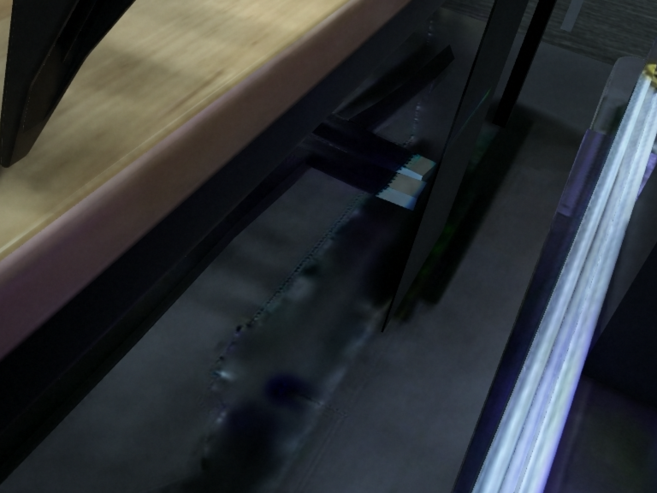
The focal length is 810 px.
(1) Does the surface at (x=14, y=271) appear closer to the camera than the surface at (x=115, y=109) in this picture?
(a) No
(b) Yes
Solution: (b)
(2) The surface at (x=280, y=77) further away than the surface at (x=143, y=180)?
(a) Yes
(b) No
Solution: (a)
(3) How far does the camera sit from the surface at (x=76, y=20)?
(a) 516 millimeters
(b) 237 millimeters
(c) 50 millimeters
(d) 109 millimeters
Solution: (b)
(4) Please tell me whether the surface at (x=86, y=54) or the surface at (x=269, y=111) is farther from the camera.
(a) the surface at (x=86, y=54)
(b) the surface at (x=269, y=111)
Solution: (b)
(5) Estimate the real-world distance between the surface at (x=86, y=54) and the surface at (x=14, y=271).
(a) 35 millimeters
(b) 72 millimeters
Solution: (b)
